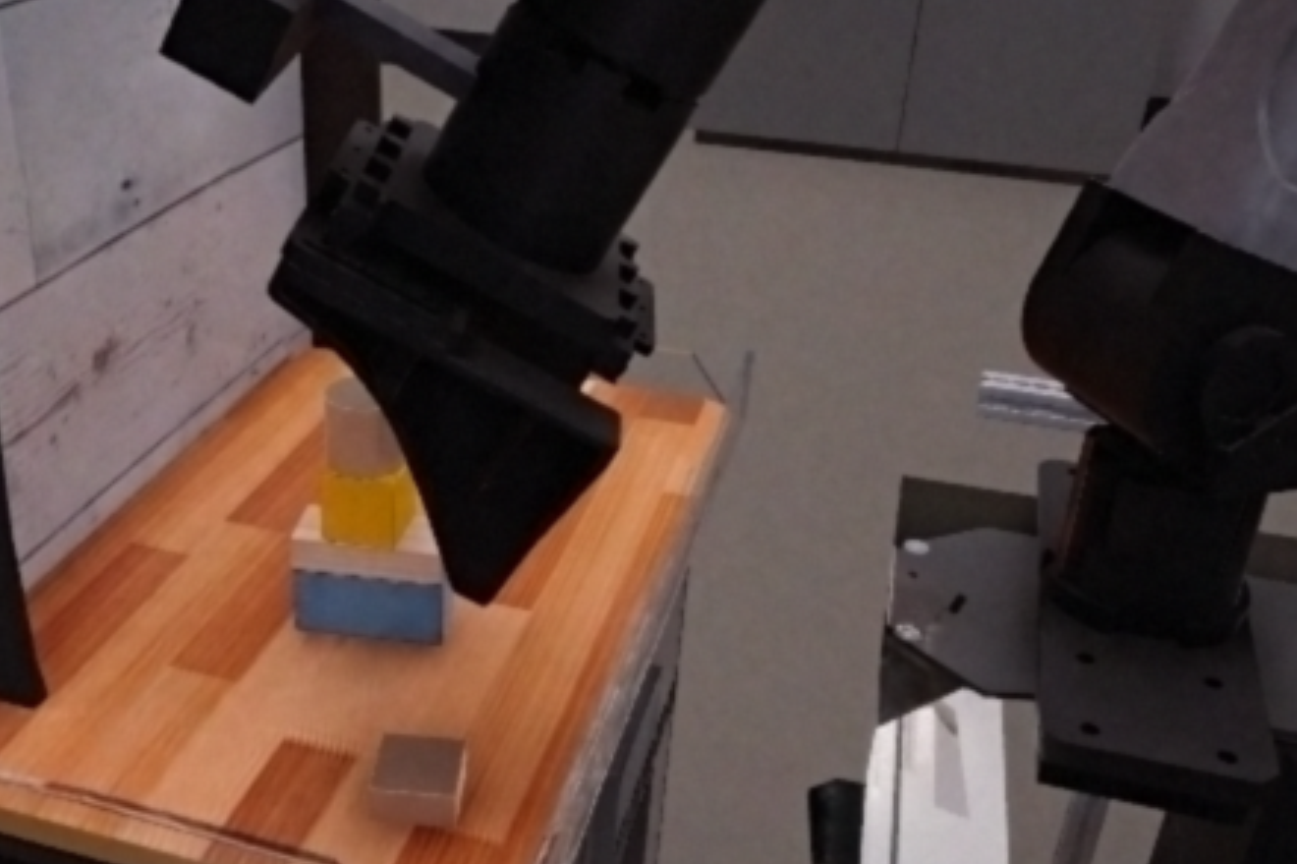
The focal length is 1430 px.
The real width of the small wooden block at pixel [428, 782] is roughly 3.0 centimetres.
Measured in 3D, the distance from the yellow block at pixel [390, 514] to the long flat wooden block at pixel [402, 564] is 2.3 centimetres.
Comparing the small wooden block at pixel [428, 782] with the blue block at pixel [340, 597], the nearer to the camera is the small wooden block.
As the crow flies, the small wooden block at pixel [428, 782] to the blue block at pixel [340, 597] is 11.0 centimetres.
